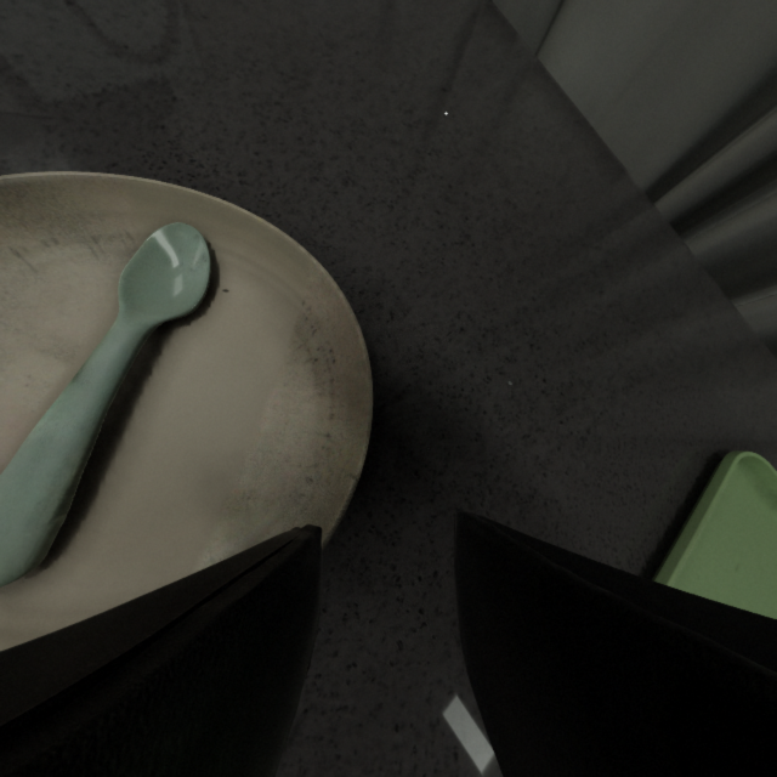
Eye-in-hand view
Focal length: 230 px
**Question:** What's the lateral misalignment of point (47, 562) relative to the jaws in centimeters? Roughly is fine.
**Answer:** Left: 13cm.

**Question:** What's the straight-line gap from fingertip to the plastic spoon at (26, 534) in centimeters? Roughly is fine.
**Answer:** Approx. 13cm.

**Question:** Point (345, 349) is how far from the camera in centimeters? Roughly is fine.
**Answer:** Approx. 12cm.

**Question:** Left or right: where is point (114, 586) relative to the jaws?
**Answer:** Left.

**Question:** In the wrist cam, what up/down offset separates the end effector's pointing axis from point (345, 349) in centimeters? Roughly is fine.
**Answer:** Up: 8cm.

**Question:** How far in the gripper's pointing direction does point (47, 562) lie beyond the fingertips in centimeters? Roughly is fine.
**Answer:** Approx. 4cm.

